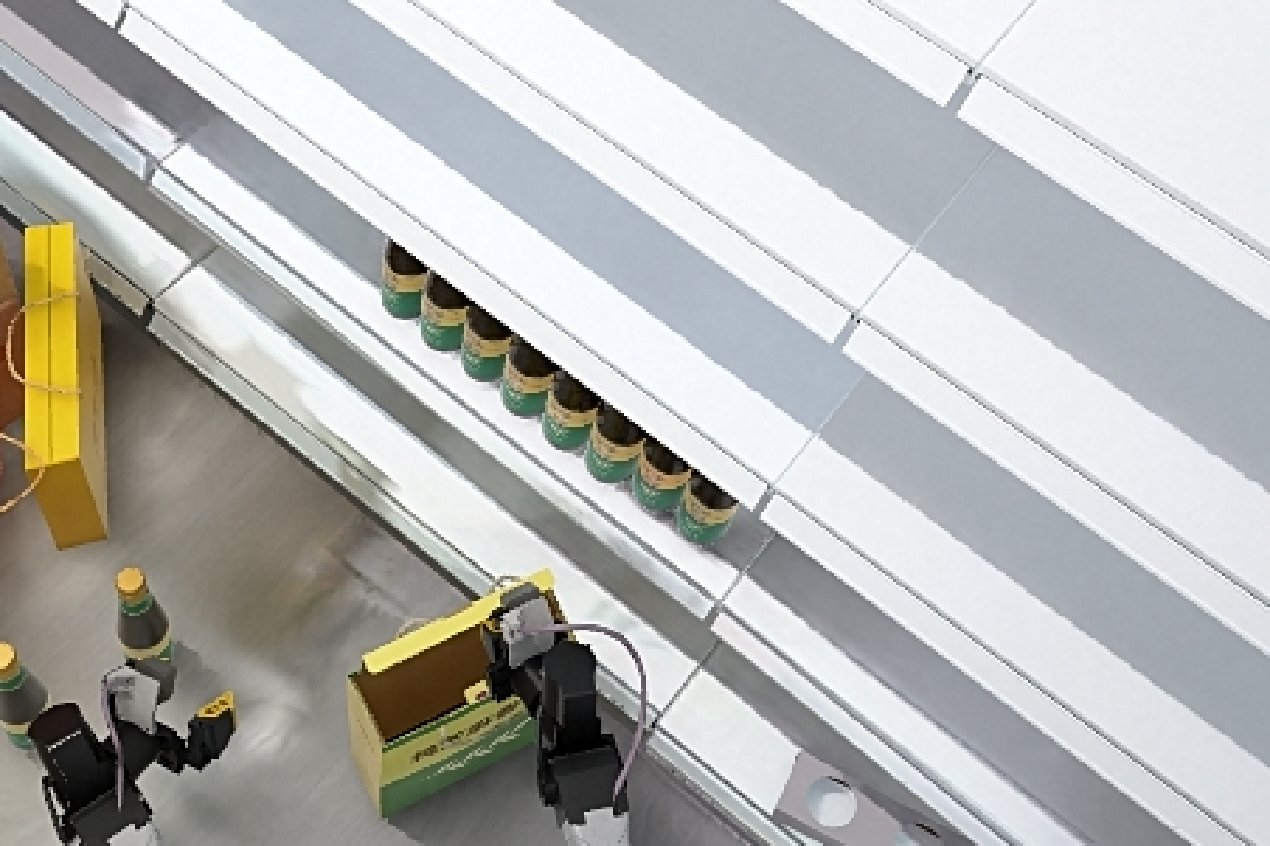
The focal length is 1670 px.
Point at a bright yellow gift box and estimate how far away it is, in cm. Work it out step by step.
Location: (51, 338)
Endpoints: (47, 225), (64, 550)
Apparent size = sqrt((64 - 47)**2 + (550 - 225)**2) = 325 px
Physical size ~ 43.1 cm
Depth = focal length * physical size / apparent size = 1670 * 43.1 / 325 = 221.5 cm
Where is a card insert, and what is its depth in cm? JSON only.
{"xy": [855, 844], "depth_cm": 200.0}
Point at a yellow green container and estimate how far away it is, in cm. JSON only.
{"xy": [434, 765], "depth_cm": 200.0}
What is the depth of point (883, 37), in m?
1.14
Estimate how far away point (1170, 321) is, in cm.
141.0
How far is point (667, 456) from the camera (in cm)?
182.6
